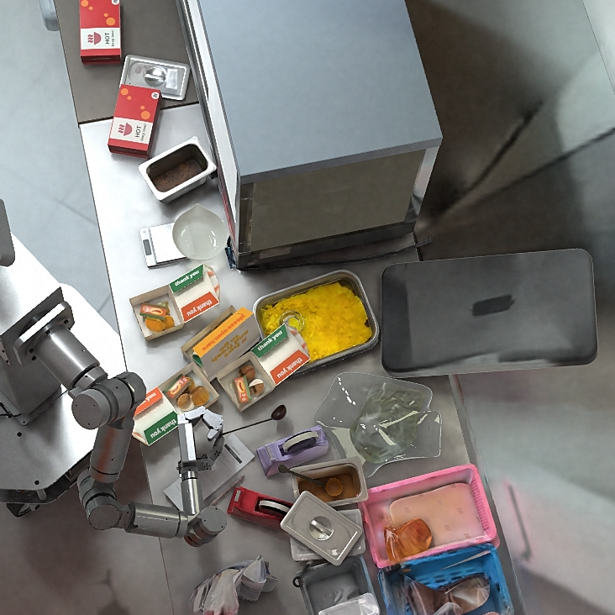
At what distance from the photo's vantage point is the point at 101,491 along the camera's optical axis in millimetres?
3776

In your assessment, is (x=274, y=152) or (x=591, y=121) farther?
(x=591, y=121)

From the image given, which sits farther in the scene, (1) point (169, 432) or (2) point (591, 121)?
(2) point (591, 121)

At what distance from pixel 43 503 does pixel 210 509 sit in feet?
3.111

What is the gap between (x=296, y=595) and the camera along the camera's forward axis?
402.8cm

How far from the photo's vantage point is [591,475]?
417.5 cm

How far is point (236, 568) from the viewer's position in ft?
12.866

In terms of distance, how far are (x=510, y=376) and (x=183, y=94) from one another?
114.7 centimetres

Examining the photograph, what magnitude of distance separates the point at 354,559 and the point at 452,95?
131.7 cm

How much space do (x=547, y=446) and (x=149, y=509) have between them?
1.052 meters

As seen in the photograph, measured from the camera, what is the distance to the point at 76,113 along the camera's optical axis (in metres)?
4.407

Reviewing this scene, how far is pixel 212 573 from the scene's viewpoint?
13.238ft

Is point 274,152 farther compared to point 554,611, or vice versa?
point 554,611

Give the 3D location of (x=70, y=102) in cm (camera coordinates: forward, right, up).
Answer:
(527.7, -75.6, 65.4)

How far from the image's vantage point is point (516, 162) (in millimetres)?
4440

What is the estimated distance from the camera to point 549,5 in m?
4.600

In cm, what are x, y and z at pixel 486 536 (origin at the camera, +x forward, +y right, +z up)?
(404.5, 43.7, -55.8)
